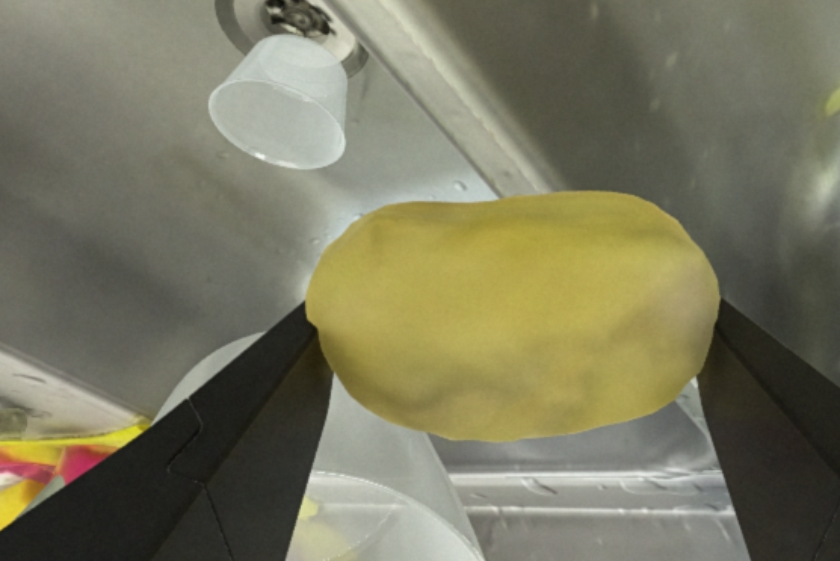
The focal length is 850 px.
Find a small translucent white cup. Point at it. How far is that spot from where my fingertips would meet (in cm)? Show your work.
Where the fingertips would meet: pixel (515, 311), depth ≈ 14.8 cm
Small translucent white cup: pixel (268, 103), depth ≈ 45.3 cm
Forward = object depth - fingertip depth = 45.3 - 14.8 = 30.5 cm
Right of the fingertips ≈ -12.4 cm
Down from the fingertips ≈ -8.6 cm
Total distance = √(forward² + right² + down²) = √(30.5² + (-12.4)² + (-8.6)²) = 34.0 cm
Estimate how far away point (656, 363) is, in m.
0.132
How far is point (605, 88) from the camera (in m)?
0.272
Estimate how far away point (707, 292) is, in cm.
13.1
